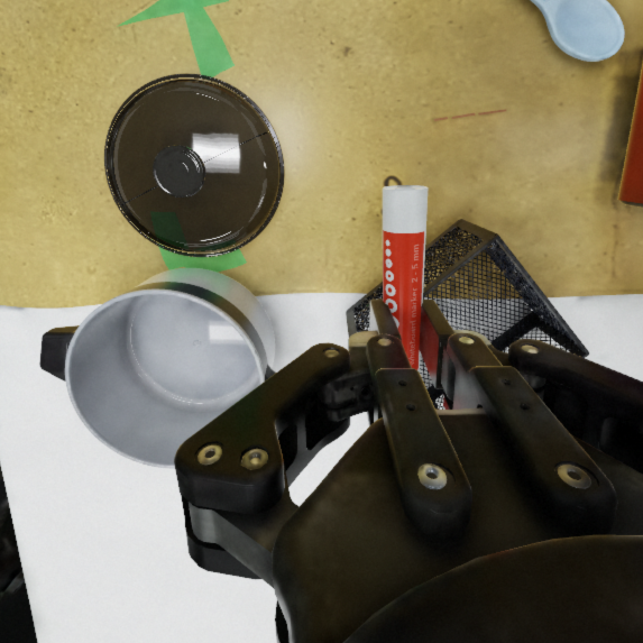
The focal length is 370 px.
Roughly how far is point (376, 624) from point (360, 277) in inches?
9.46

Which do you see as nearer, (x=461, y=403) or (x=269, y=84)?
(x=461, y=403)

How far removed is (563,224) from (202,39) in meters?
0.28

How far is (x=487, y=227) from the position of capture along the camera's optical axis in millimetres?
256

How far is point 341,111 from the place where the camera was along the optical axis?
8.82 inches

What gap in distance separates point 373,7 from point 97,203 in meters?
0.23

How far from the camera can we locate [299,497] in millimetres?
365

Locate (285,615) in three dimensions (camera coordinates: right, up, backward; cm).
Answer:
(-0.5, -4.3, -6.9)

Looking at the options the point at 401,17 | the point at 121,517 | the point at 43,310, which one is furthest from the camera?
the point at 121,517

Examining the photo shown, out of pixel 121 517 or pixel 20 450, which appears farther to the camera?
pixel 121 517

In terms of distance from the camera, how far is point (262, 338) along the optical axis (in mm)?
258

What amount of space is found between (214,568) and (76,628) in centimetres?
46.9

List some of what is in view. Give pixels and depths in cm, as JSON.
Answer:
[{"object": "black mesh basket", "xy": [531, 296], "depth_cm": 24.4}, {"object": "dark pot lid", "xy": [184, 143], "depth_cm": 22.0}]

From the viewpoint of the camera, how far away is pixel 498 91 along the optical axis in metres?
0.21

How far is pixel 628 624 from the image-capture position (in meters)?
0.04

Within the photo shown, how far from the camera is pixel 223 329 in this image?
292 mm

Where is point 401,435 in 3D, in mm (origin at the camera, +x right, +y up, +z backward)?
(17, -21, -83)

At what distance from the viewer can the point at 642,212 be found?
0.812ft
